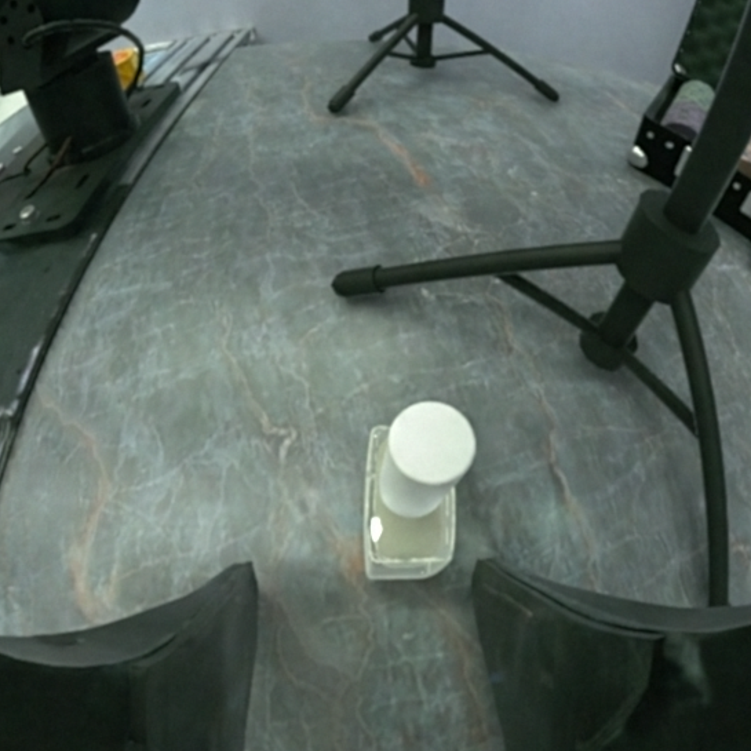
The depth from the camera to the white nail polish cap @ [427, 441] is eight centimetres.
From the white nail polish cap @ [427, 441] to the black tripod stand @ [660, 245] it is nine centimetres.
